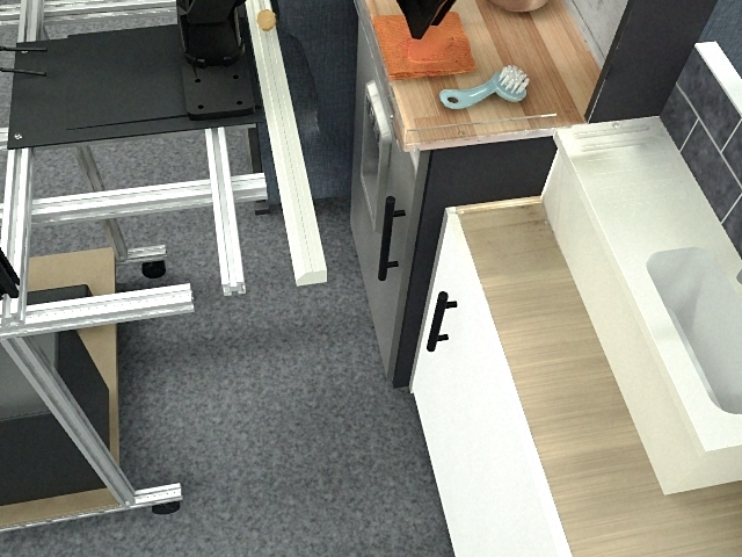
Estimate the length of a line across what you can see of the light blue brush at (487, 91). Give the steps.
True size ≈ 9.6 cm
Opposite edges: (447, 107), (526, 78)
Size in pixels = √((526 − 447)² + (107 − 78)²) = 84 px
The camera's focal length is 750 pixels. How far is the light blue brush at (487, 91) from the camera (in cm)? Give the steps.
Distance = focal length × true size / size in pixels = 750 × 9.6 / 84 = 85.7 cm
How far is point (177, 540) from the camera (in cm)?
113.0
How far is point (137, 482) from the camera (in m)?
1.176
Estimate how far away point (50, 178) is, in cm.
151.0
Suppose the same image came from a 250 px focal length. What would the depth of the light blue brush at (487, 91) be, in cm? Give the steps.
Distance = focal length × true size / size in pixels = 250 × 9.6 / 84 = 28.6 cm
